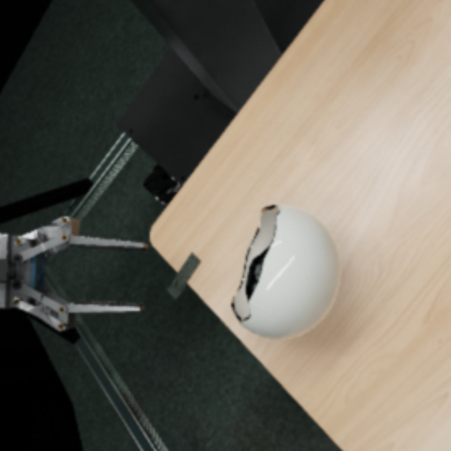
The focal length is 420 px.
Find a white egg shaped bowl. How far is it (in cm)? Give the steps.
Position in the image: (272, 284)
Endpoints: (271, 338), (310, 214)
Size in the image = sqrt((310 - 271)^2 + (338 - 214)^2) = 130 px
Actual size: about 12.8 cm
Depth = focal length * actual size / size in the image = 420 * 12.8 / 130 = 41.4 cm
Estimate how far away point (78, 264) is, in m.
1.582
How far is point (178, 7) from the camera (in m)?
0.646
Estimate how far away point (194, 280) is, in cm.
57.3
